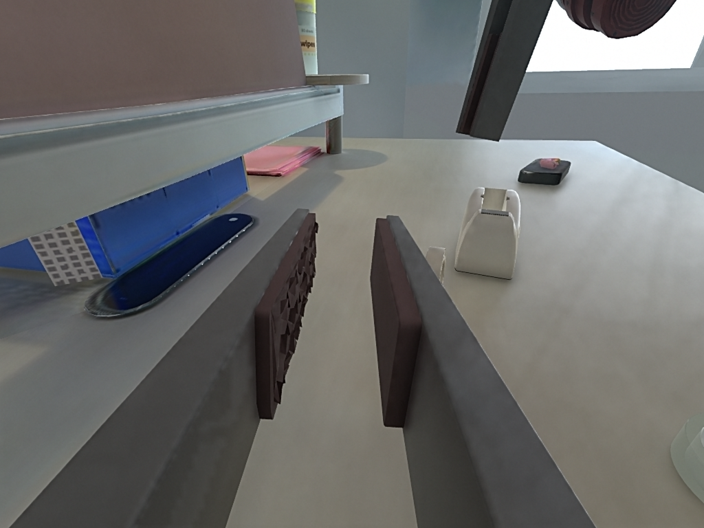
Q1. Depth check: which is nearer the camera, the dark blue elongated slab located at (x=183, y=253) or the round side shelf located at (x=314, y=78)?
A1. Closer: the dark blue elongated slab

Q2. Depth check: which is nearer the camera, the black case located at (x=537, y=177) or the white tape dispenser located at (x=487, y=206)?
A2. Closer: the white tape dispenser

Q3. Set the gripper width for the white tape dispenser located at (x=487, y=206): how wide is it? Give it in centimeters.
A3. About 4.9 centimeters, judging by the image.

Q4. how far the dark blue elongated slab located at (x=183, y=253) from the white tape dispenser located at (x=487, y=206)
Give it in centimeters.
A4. Roughly 32.1 centimeters.

